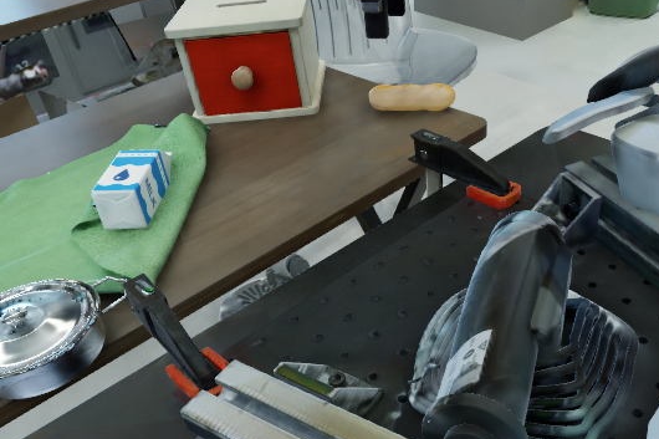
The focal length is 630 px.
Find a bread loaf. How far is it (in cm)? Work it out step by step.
Location: (398, 101)
Edge pixels: (369, 97), (456, 97)
Size in pixels = 456 − 369 = 87 px
Real size ≈ 9.8 cm
Distance = focal length × real size / size in pixels = 630 × 9.8 / 87 = 71.0 cm
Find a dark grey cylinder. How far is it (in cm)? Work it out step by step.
Location: (532, 277)
Edge pixels: (445, 302), (614, 419)
Size in pixels = √((614 − 445)² + (419 − 302)²) = 206 px
Real size ≈ 12.5 cm
Distance = focal length × real size / size in pixels = 630 × 12.5 / 206 = 38.2 cm
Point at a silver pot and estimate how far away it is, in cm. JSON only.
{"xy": [96, 335], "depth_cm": 44.7}
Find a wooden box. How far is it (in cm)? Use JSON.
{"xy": [255, 27], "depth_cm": 67.1}
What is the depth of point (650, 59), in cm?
42.7
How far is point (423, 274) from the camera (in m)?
0.442
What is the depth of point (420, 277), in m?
0.439
